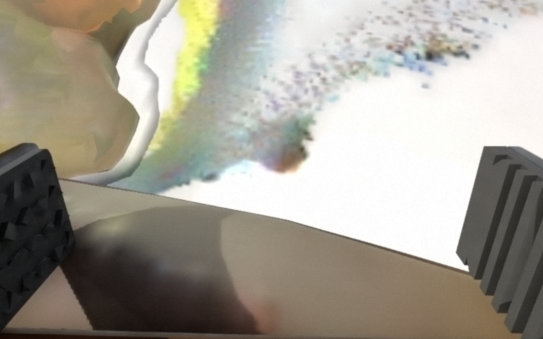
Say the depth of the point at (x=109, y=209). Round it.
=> 8 centimeters
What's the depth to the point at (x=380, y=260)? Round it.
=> 9 centimeters
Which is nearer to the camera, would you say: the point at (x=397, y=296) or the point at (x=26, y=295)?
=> the point at (x=26, y=295)
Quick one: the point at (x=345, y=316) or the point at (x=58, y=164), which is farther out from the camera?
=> the point at (x=58, y=164)
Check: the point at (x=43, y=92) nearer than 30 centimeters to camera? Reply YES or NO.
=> YES
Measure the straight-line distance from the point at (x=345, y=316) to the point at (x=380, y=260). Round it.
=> 2 centimeters
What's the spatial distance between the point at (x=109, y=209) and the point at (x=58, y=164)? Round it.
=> 16 centimeters
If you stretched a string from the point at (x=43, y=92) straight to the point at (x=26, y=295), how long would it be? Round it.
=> 19 centimeters
